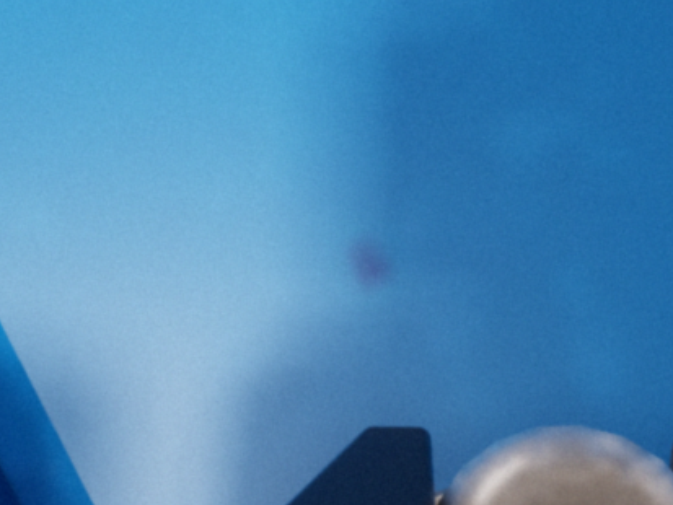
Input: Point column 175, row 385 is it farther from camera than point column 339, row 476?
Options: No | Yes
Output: Yes
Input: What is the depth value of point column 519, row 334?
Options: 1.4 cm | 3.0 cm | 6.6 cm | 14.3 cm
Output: 14.3 cm
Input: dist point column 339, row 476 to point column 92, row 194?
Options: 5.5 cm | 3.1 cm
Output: 5.5 cm
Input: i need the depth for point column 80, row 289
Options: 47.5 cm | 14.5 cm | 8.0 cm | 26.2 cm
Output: 14.5 cm
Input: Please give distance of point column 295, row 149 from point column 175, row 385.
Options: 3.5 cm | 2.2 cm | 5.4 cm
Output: 2.2 cm
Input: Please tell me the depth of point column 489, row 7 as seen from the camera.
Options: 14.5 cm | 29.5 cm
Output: 14.5 cm
